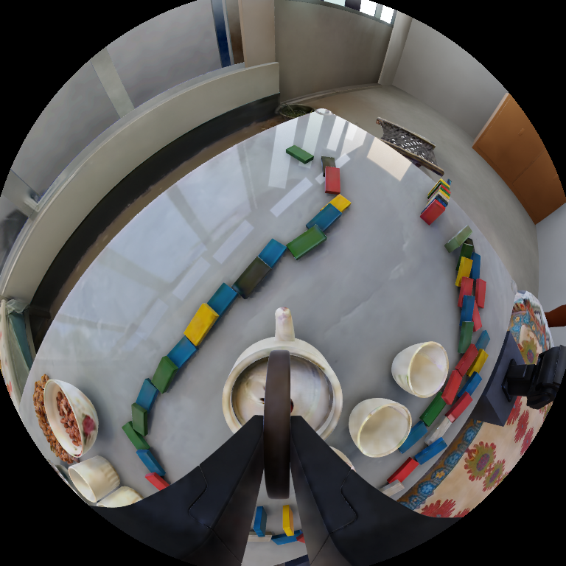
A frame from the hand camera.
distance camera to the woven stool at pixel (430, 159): 0.552 m
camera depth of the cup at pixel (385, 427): 0.164 m
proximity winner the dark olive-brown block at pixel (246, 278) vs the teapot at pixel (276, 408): The teapot
